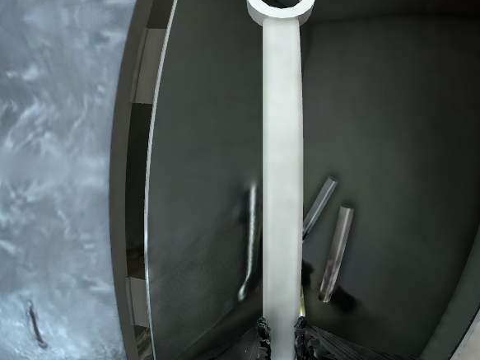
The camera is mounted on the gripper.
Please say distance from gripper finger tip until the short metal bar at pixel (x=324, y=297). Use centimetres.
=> 21.4 cm
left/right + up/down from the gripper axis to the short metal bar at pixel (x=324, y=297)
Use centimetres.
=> 6.0 cm to the right; 8.0 cm down
